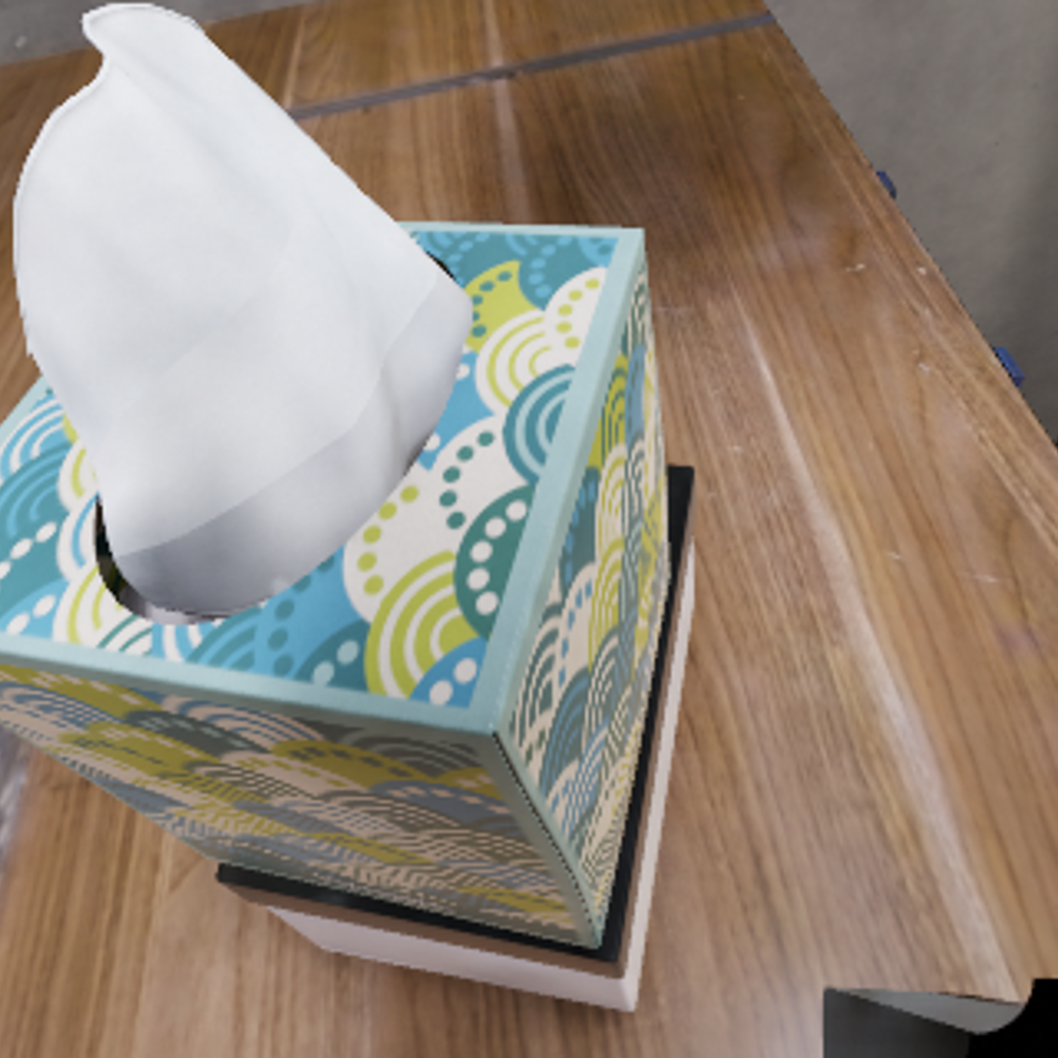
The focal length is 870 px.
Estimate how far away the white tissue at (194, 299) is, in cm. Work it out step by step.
Real span: about 5.7 cm
Edge pixels: (71, 422), (332, 162)
Span in the image = sqrt((332 - 71)^2 + (422 - 162)^2) = 368 px
Distance from the camera = focal length * real span / span in the image = 870 * 5.7 / 368 = 13.5 cm
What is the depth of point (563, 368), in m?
0.152
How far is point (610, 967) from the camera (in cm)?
21.5
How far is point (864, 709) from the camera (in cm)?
32.7
